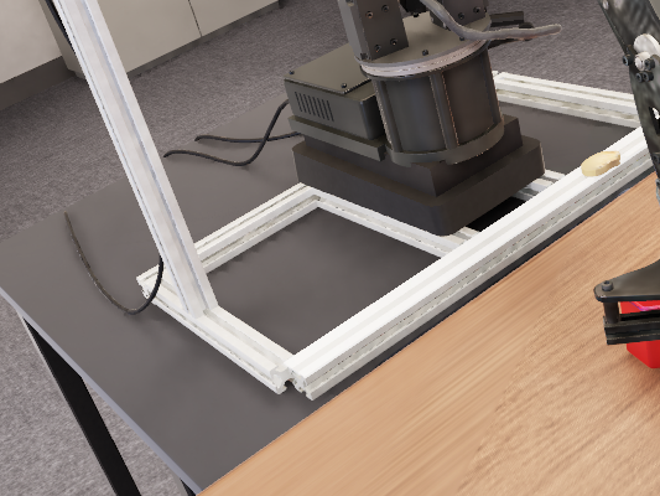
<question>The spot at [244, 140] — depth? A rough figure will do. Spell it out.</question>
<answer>Ninety-eight centimetres.</answer>
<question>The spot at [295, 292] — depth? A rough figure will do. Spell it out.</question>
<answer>Seventy-one centimetres.</answer>
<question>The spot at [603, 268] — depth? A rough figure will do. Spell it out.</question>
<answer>Sixty centimetres.</answer>
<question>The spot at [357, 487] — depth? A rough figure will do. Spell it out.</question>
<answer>Forty-nine centimetres.</answer>
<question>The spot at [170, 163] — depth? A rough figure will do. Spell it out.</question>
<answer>One hundred centimetres.</answer>
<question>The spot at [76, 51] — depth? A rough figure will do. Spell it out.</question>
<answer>Fifty-nine centimetres.</answer>
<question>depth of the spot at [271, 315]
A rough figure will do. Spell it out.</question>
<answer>Sixty-nine centimetres.</answer>
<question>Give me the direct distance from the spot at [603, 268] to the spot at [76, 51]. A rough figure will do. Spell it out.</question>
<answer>Thirty-six centimetres.</answer>
